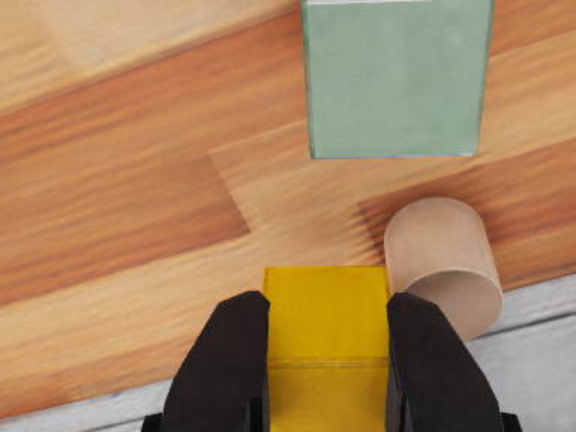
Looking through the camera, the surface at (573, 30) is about 18 cm away.
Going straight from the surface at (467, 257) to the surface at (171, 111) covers 8 cm.
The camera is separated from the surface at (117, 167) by 20 cm.
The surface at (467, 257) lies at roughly 19 cm from the camera.
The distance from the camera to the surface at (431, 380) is 14 cm.
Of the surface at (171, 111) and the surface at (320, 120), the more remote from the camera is the surface at (171, 111).
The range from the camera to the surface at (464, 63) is 12 cm.
